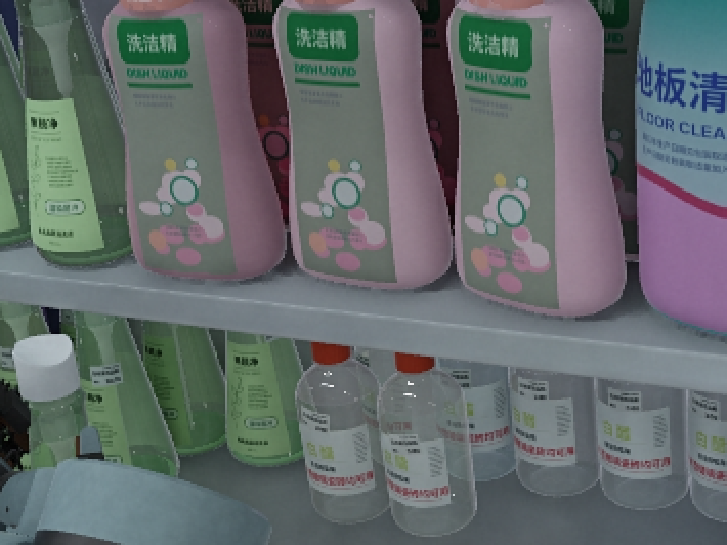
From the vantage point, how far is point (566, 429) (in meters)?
1.26

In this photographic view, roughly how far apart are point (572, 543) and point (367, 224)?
1.312 ft

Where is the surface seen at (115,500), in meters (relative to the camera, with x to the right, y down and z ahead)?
(-0.096, 0.088, 0.601)

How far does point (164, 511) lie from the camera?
599 mm

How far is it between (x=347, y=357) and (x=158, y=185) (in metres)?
0.30

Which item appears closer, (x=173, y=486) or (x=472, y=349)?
(x=173, y=486)

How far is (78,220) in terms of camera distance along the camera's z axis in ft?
3.45

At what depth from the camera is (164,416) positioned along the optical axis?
141.4 cm

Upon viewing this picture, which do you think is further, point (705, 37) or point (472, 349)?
point (472, 349)

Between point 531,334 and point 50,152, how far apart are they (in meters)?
0.35

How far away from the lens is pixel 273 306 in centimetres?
98.4

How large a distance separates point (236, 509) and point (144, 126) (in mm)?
430

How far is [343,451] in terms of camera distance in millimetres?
1257

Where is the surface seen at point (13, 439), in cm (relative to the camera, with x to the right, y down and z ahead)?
(-25.1, 12.0, 111.0)

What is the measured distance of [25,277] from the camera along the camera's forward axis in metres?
1.07

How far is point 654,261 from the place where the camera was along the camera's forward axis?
883mm
